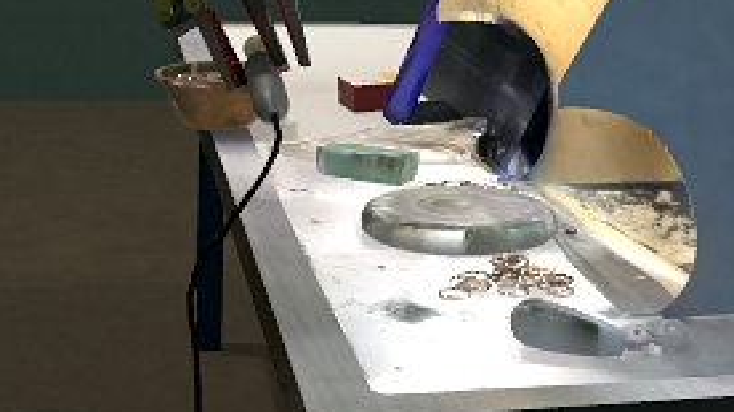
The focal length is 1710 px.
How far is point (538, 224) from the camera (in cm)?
110.0
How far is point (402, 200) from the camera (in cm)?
113.8
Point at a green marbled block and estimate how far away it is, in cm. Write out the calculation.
Pixel: (339, 163)
Edge pixels: (316, 156), (417, 170)
Size in pixels = √((417 − 316)² + (170 − 156)²) = 102 px
True size ≈ 7.6 cm
Depth = focal length × true size ÷ size in pixels = 1710 × 7.6 ÷ 102 = 127.4 cm
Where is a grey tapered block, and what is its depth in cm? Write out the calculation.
Pixel: (530, 314)
Edge pixels: (510, 317), (624, 345)
Size in pixels = √((624 − 510)² + (345 − 317)²) = 117 px
True size ≈ 6.2 cm
Depth = focal length × true size ÷ size in pixels = 1710 × 6.2 ÷ 117 = 90.6 cm
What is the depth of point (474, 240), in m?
1.07
